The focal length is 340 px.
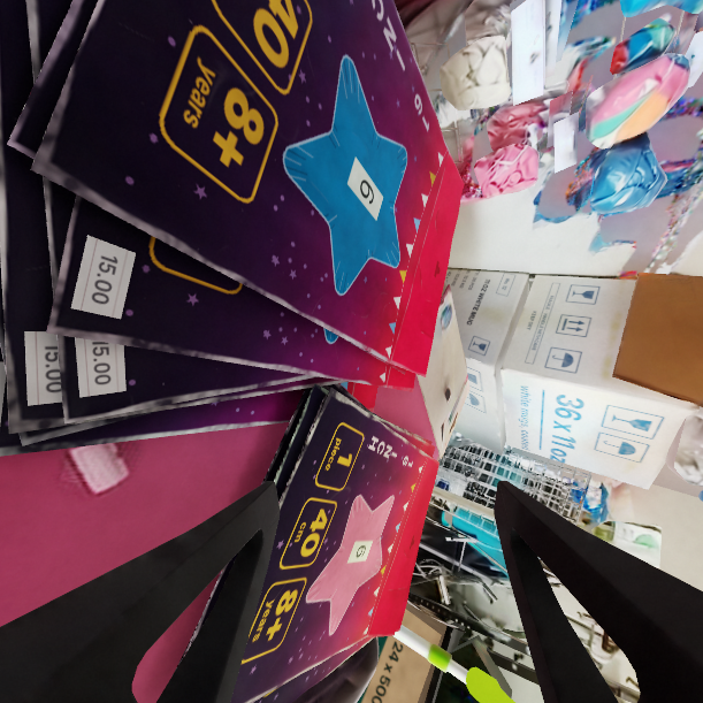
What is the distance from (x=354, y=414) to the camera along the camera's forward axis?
214mm

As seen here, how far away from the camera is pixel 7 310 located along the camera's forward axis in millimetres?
100

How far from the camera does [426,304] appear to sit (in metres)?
0.267

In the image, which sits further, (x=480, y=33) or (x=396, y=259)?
(x=480, y=33)

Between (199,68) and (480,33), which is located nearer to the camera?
(199,68)

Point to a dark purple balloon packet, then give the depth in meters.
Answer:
(28, 333), 0.103 meters

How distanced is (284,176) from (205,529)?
0.433 ft

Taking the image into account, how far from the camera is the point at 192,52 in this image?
0.115 meters

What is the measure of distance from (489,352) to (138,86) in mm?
685

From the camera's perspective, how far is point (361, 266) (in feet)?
0.654

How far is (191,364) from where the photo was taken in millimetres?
138

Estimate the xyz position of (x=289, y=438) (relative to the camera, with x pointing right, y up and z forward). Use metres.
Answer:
(-0.034, -0.051, 0.195)

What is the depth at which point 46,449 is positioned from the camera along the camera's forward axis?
0.119 metres

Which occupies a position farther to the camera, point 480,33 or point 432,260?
point 480,33

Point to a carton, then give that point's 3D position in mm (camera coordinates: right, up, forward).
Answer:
(606, 383), at (449, -58, 545)

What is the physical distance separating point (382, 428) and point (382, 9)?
0.780 feet

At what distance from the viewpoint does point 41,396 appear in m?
0.107

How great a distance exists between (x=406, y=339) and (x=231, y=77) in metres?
0.175

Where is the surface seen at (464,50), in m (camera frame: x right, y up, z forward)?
(0.128, 0.328, 0.386)
